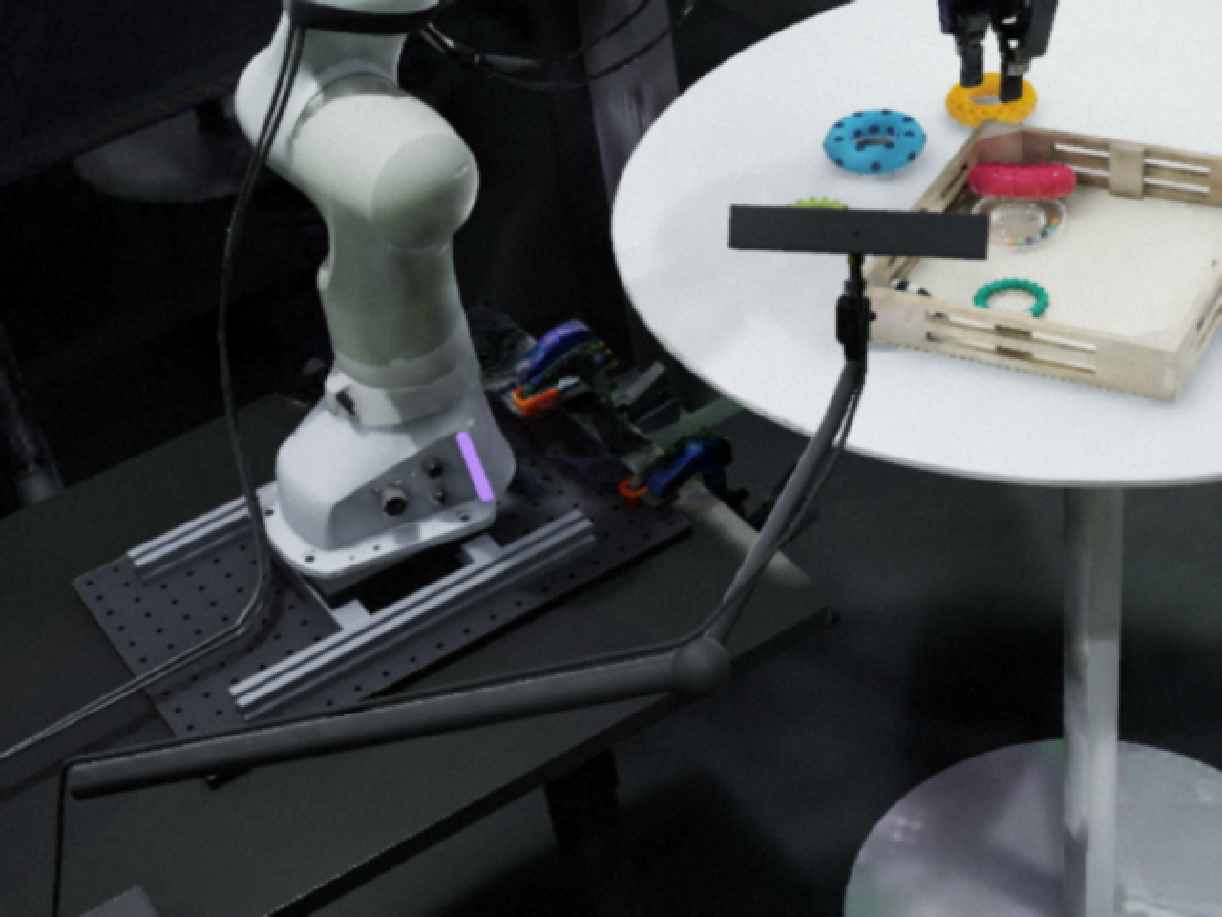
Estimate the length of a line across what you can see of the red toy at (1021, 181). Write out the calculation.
Real size ~ 9.5 cm
Opposite edges: (968, 181), (1076, 181)
Size in pixels = 1076 - 968 = 108 px
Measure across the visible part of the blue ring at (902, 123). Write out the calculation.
Real size ~ 9.8 cm
Opposite edges: (823, 142), (926, 142)
Size in pixels = 926 - 823 = 103 px
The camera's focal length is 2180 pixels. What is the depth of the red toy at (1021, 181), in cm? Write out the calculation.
Depth = focal length * real size / size in pixels = 2180 * 9.5 / 108 = 191.8 cm
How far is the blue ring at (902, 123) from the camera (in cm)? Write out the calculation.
Depth = focal length * real size / size in pixels = 2180 * 9.8 / 103 = 207.4 cm
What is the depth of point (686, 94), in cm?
224.9
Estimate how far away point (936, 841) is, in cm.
278.4
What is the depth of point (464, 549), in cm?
182.7
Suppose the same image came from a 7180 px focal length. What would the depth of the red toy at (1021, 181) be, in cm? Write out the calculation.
Depth = focal length * real size / size in pixels = 7180 * 9.5 / 108 = 631.6 cm
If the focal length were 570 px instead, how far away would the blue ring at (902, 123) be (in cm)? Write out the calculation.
Depth = focal length * real size / size in pixels = 570 * 9.8 / 103 = 54.2 cm
